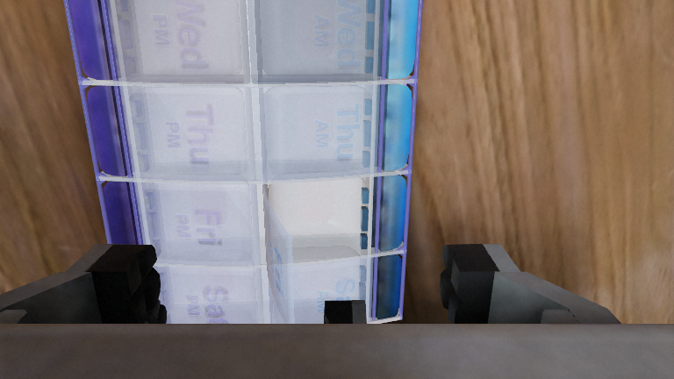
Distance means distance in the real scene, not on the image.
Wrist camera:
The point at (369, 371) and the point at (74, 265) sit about 83 mm from each other.
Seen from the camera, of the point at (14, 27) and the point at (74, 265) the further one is the point at (14, 27).
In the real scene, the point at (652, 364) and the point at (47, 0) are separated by 189 mm, point to point.
